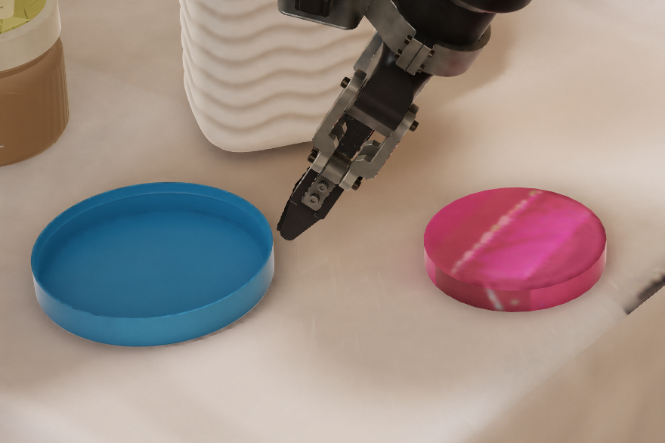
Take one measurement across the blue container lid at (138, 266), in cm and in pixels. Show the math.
Real span ~ 13.2 cm
Opposite edges: (34, 281), (273, 247)
Span in pixels = sqrt((273 - 34)**2 + (281 - 247)**2) = 241 px
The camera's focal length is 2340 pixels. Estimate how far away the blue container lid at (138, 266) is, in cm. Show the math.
Depth = focal length * real span / span in pixels = 2340 * 13.2 / 241 = 128.2 cm
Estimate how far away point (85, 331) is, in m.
1.231
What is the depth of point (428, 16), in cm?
112.5
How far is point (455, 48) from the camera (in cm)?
113.3
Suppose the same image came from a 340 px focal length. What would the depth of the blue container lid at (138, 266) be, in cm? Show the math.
Depth = focal length * real span / span in pixels = 340 * 13.2 / 241 = 18.6 cm
